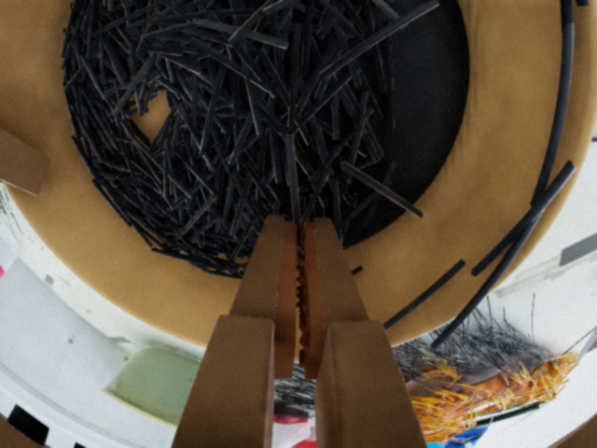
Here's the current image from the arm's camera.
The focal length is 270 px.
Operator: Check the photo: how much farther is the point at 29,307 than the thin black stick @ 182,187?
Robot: 140 millimetres.
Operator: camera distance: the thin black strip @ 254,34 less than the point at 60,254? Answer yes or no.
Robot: Yes.
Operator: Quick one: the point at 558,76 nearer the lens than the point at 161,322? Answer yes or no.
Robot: Yes.
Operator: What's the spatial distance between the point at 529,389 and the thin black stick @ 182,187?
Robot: It comes to 341 millimetres.
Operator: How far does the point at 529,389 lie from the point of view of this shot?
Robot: Somewhere near 163 millimetres.
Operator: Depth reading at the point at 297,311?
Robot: Estimated at 85 millimetres.
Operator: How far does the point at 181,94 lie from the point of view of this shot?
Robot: Approximately 65 millimetres.
